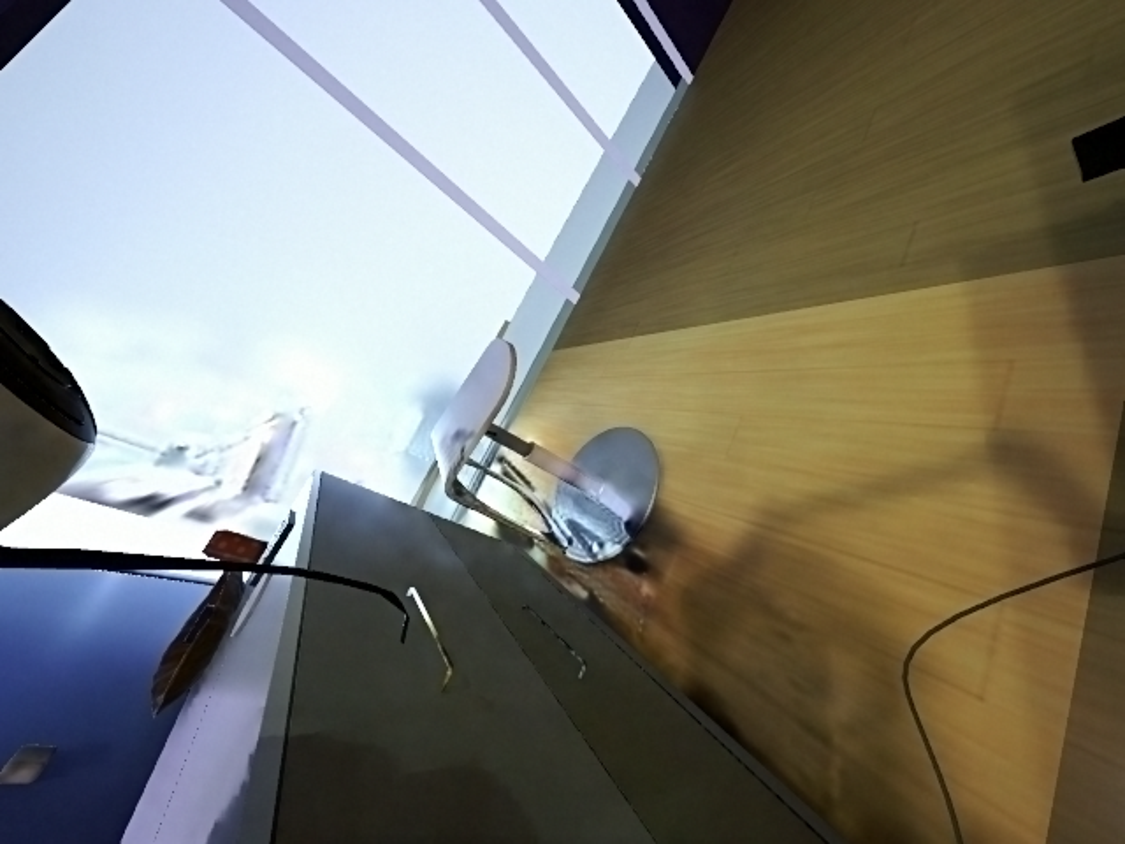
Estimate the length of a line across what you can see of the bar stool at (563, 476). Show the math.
Physical size: about 67.9 cm
Edge pixels: (450, 401), (641, 528)
Apparent size = sqrt((641 - 450)^2 + (528 - 401)^2) = 229 px
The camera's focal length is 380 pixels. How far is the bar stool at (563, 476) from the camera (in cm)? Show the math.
Distance = focal length * physical size / apparent size = 380 * 67.9 / 229 = 112.7 cm
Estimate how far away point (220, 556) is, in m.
0.898
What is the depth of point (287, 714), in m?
0.329
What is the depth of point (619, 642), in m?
0.957
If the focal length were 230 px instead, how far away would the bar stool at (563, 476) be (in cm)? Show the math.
Distance = focal length * physical size / apparent size = 230 * 67.9 / 229 = 68.2 cm
